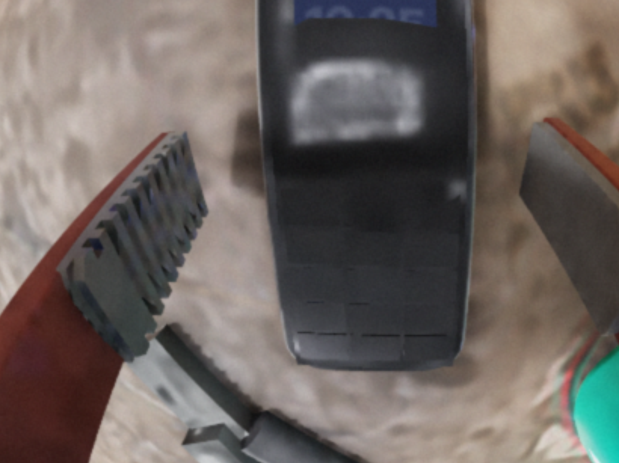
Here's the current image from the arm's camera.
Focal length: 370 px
1. Find: distance between gripper tips and the spot at <485, 76>. (Unit: cm) Format: JSON
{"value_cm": 4.0}
